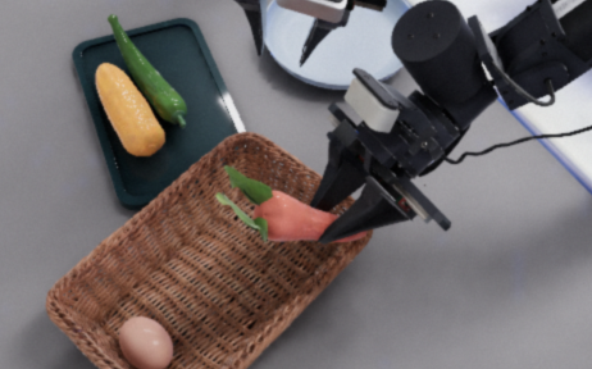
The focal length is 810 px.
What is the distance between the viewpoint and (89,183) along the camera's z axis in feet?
3.030

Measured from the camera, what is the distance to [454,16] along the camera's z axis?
0.647 metres

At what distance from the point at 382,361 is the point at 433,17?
1.123 ft

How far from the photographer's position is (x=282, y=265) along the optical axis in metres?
0.844

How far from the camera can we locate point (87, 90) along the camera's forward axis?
3.257 ft

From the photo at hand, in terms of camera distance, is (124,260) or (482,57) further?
(124,260)

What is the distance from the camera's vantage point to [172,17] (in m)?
1.080

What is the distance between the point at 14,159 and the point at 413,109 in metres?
0.496

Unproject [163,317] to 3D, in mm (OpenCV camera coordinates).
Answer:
(-131, 131, 810)

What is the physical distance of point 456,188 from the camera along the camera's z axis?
92.0 centimetres

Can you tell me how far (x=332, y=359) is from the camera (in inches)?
31.49

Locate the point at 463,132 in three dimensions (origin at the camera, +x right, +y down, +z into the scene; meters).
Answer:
(0.156, -0.049, 0.756)

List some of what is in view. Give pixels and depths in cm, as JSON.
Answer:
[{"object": "corn", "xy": [140, 123], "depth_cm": 91.1}, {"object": "pink egg", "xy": [137, 335], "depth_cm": 75.7}, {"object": "carrot", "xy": [285, 218], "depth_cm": 67.7}, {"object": "brown wicker basket", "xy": [108, 355], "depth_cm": 75.3}, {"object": "green vegetable", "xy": [139, 69], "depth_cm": 98.5}]

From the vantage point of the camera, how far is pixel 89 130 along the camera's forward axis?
96.9 centimetres

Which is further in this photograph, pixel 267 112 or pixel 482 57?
pixel 267 112

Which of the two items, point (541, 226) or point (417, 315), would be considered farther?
point (541, 226)

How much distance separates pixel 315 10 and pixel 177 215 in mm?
279

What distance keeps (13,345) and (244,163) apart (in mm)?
308
